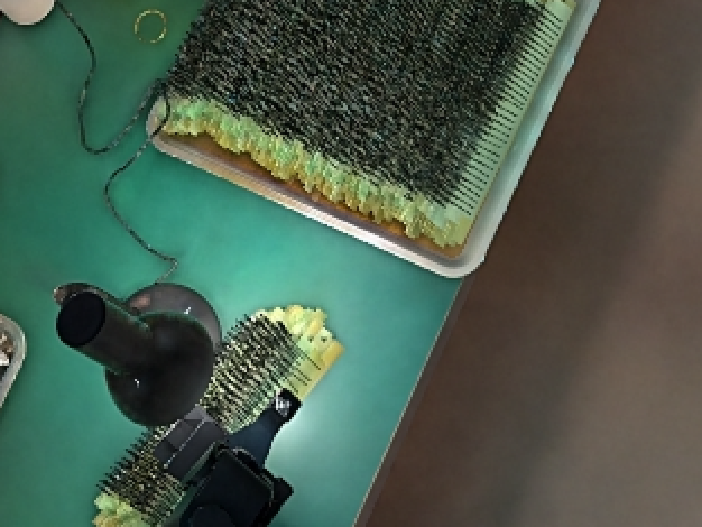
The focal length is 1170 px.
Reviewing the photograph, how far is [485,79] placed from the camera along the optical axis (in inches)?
53.95

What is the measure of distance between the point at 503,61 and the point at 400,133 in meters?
0.147

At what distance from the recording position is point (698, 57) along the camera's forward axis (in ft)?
7.072

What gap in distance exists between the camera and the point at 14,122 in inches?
57.09

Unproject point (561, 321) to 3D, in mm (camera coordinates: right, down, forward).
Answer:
(361, 98, 2082)

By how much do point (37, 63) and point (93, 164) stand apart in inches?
6.32

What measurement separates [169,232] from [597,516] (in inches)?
38.61

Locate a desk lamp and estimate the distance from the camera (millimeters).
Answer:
(162, 353), 1089 millimeters

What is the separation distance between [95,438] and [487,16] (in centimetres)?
67.0

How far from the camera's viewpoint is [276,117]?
1366mm

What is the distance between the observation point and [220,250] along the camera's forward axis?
139.3 centimetres

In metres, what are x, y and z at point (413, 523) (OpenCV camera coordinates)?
(0.102, 0.434, 2.036)

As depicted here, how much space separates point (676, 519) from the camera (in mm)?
2004

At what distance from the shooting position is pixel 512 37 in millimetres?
1375

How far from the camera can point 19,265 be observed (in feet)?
4.630
